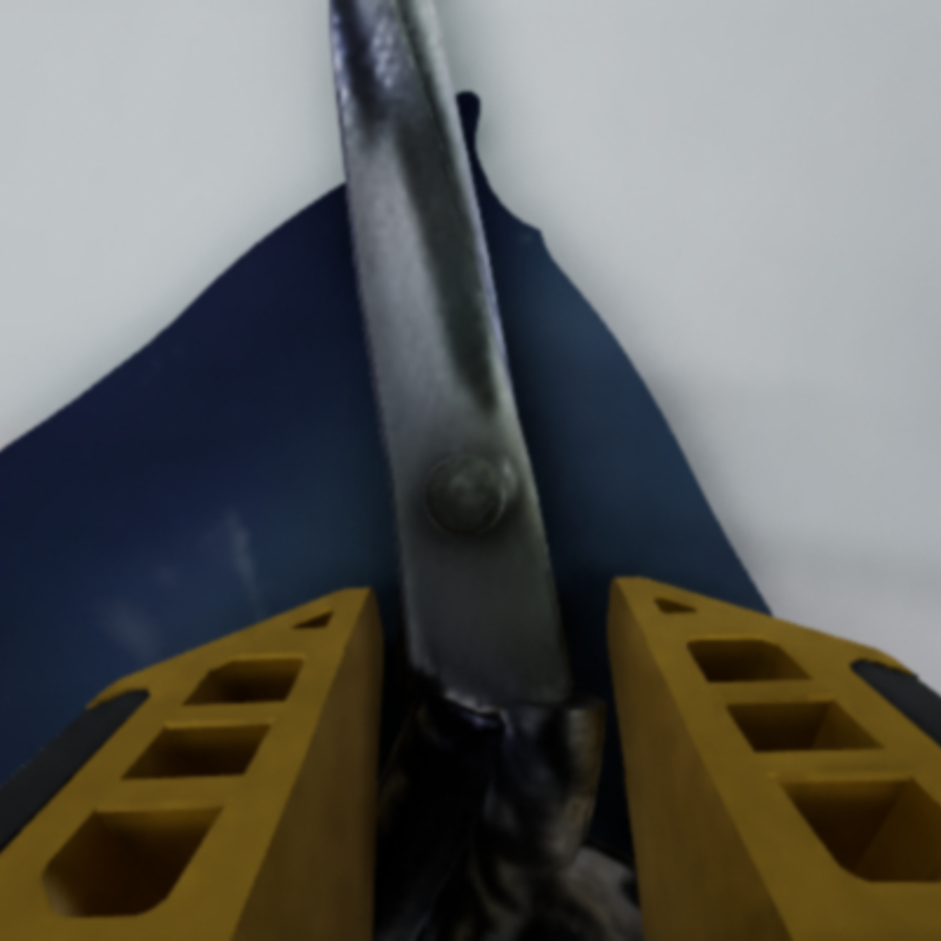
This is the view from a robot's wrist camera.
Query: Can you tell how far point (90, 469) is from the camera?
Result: About 10.8 cm from the camera.
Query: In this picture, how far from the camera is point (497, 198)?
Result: 11.5 cm, roughly.
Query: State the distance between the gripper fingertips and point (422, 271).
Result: Distance is 5.4 cm.
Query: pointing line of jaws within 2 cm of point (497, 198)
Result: no
